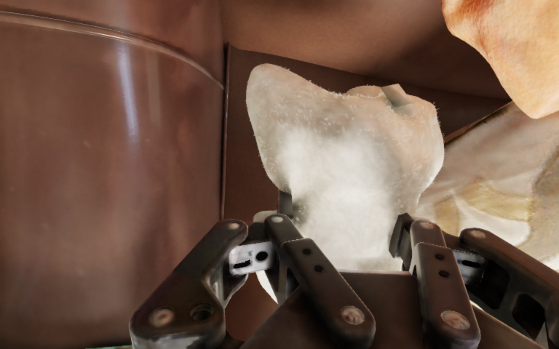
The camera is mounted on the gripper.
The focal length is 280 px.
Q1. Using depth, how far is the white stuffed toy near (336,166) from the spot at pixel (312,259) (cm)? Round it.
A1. 5cm.

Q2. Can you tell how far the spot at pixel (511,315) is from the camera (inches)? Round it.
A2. 4in.

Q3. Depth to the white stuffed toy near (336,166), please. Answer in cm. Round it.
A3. 13cm.

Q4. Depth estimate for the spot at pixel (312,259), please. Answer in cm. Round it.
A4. 9cm.

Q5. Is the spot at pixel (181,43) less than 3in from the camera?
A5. No.

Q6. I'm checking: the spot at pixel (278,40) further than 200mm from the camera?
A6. Yes.

